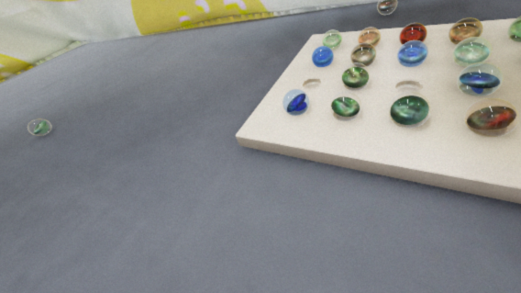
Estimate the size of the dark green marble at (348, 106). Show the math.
True size: about 1.3 cm
Edge pixels: (330, 106), (361, 106)
Apparent size = 361 - 330 = 31 px
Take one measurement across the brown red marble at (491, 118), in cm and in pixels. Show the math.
True size: about 1.3 cm
Edge pixels: (491, 98), (491, 136)
Apparent size = 136 - 98 = 38 px
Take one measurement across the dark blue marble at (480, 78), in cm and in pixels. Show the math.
True size: about 1.4 cm
Edge pixels: (480, 62), (480, 96)
Apparent size = 96 - 62 = 34 px
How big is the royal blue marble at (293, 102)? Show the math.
True size: about 1.3 cm
Edge pixels: (282, 102), (310, 102)
Apparent size = 310 - 282 = 28 px
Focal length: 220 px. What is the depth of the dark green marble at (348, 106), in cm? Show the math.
Distance from the camera = focal length * true size / apparent size = 220 * 1.3 / 31 = 9.2 cm
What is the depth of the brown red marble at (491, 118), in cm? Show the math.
Distance from the camera = focal length * true size / apparent size = 220 * 1.3 / 38 = 7.5 cm
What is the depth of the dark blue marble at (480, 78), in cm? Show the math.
Distance from the camera = focal length * true size / apparent size = 220 * 1.4 / 34 = 9.1 cm
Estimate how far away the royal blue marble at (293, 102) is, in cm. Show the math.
Distance from the camera = focal length * true size / apparent size = 220 * 1.3 / 28 = 10.2 cm
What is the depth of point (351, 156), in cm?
8.3
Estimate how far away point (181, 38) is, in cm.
32.9
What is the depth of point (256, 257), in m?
0.072
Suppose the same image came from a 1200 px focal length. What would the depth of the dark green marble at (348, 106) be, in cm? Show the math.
Distance from the camera = focal length * true size / apparent size = 1200 * 1.3 / 31 = 50.3 cm
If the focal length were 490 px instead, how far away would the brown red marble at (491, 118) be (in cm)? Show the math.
Distance from the camera = focal length * true size / apparent size = 490 * 1.3 / 38 = 16.8 cm
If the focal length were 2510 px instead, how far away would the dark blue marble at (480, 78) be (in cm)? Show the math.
Distance from the camera = focal length * true size / apparent size = 2510 * 1.4 / 34 = 103.4 cm
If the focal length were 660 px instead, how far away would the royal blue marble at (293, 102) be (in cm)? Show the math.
Distance from the camera = focal length * true size / apparent size = 660 * 1.3 / 28 = 30.6 cm
